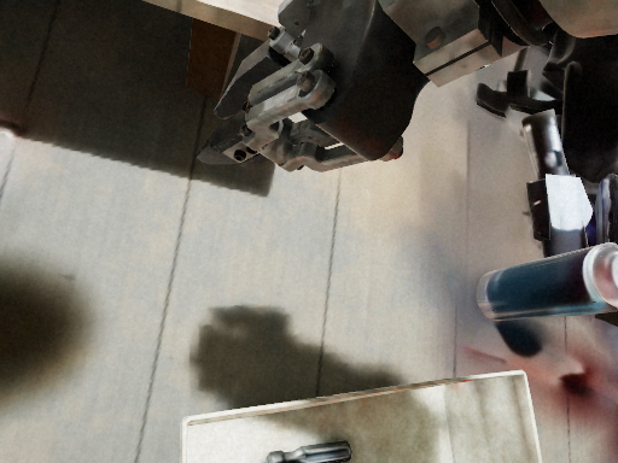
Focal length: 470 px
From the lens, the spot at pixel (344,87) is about 13 centimeters away.
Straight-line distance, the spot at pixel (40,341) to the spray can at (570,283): 54 centimeters.
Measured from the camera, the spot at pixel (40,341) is 46 centimeters away.
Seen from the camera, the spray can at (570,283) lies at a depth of 48 centimeters.
